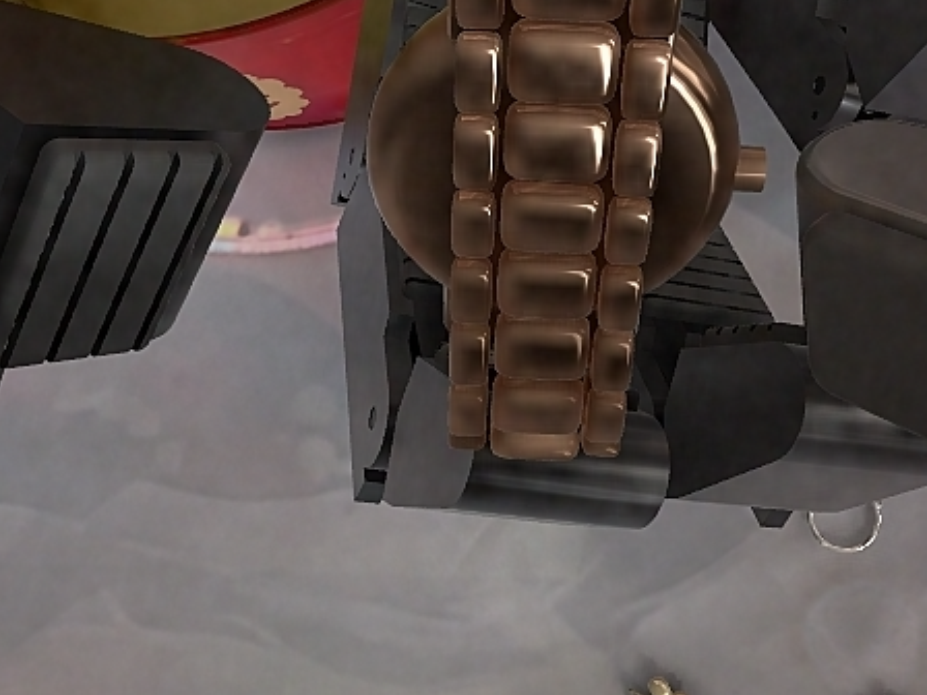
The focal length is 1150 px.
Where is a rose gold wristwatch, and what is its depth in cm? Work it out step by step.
Pixel: (623, 149)
Endpoints: (379, 89), (730, 89)
Apparent span = 730 - 379 = 351 px
Actual span ≈ 2.8 cm
Distance = focal length × actual span / apparent span = 1150 × 2.8 / 351 = 9.2 cm
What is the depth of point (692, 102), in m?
0.091
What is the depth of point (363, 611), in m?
0.356
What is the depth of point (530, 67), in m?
0.086
